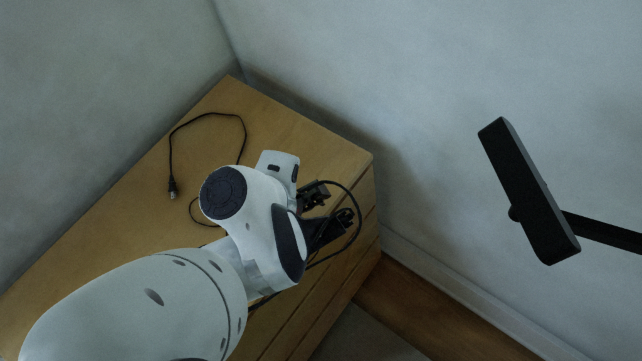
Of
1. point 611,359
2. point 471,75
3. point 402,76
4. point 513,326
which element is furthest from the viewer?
point 513,326

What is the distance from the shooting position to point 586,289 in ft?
3.188

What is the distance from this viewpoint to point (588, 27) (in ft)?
1.683

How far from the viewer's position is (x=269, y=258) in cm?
55.4

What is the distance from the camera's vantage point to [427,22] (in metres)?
0.673

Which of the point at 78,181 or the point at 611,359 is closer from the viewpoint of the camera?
the point at 78,181

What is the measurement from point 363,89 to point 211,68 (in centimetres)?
47.7

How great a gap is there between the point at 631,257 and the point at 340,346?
0.994 m

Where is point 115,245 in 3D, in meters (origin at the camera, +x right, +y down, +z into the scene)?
(-0.459, 0.146, 0.978)

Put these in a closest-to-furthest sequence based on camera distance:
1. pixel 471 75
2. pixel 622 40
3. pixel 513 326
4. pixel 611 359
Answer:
pixel 622 40
pixel 471 75
pixel 611 359
pixel 513 326

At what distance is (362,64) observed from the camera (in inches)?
34.27

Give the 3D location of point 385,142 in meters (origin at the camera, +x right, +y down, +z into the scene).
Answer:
(0.156, -0.092, 1.060)

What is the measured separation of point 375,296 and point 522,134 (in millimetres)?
1016

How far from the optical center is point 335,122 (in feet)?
3.799

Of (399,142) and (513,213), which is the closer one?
(513,213)

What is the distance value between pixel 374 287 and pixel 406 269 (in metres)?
0.138

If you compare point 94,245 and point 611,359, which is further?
point 611,359

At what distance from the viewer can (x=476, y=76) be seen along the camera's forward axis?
0.693 metres

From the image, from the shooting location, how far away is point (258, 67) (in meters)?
1.208

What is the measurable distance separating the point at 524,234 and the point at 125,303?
35.43 inches

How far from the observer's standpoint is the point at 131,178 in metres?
1.062

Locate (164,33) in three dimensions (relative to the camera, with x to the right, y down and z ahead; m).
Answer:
(-0.365, -0.343, 1.019)

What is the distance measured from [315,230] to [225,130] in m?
0.506
